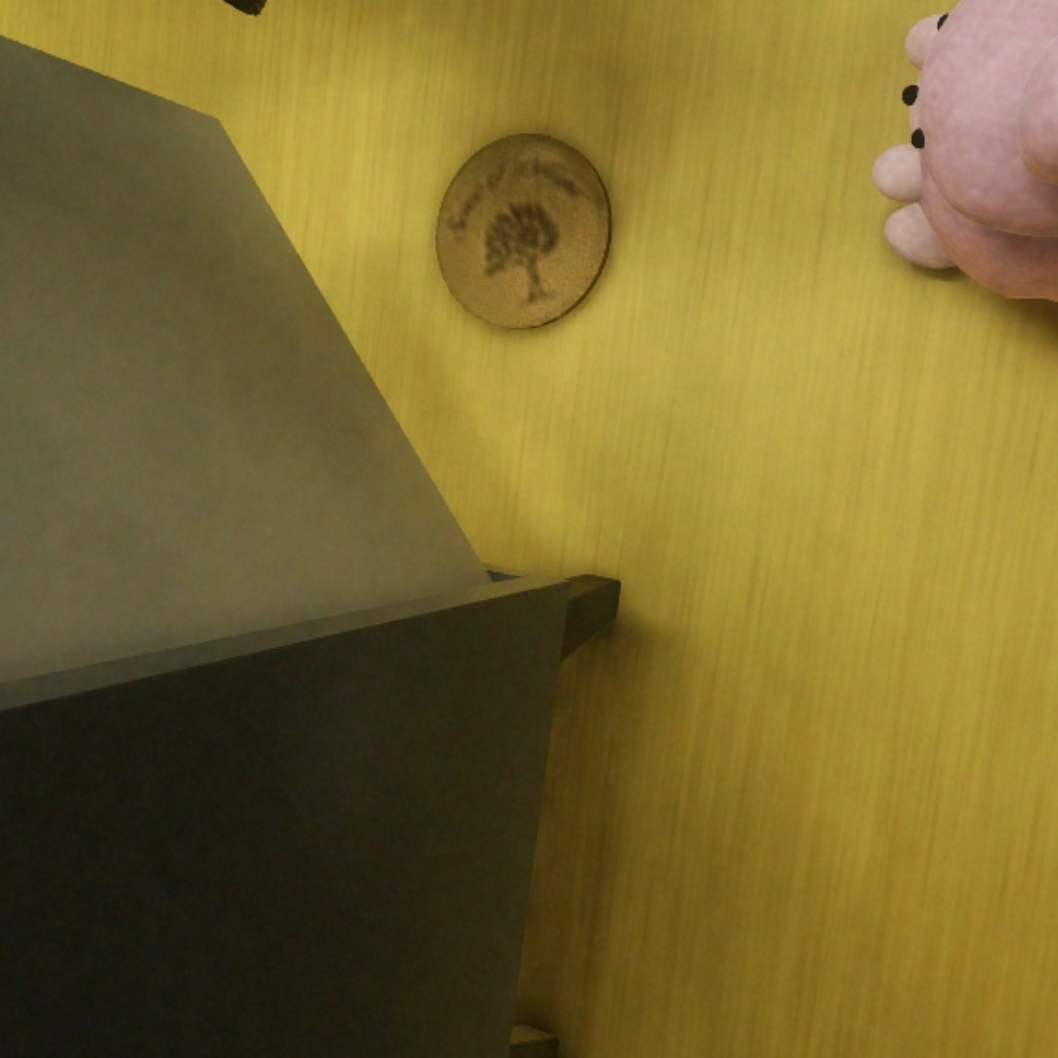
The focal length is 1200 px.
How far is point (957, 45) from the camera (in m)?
0.374
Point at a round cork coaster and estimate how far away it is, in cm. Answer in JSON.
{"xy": [527, 247], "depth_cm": 63.1}
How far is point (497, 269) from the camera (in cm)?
63.9
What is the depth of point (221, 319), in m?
0.447
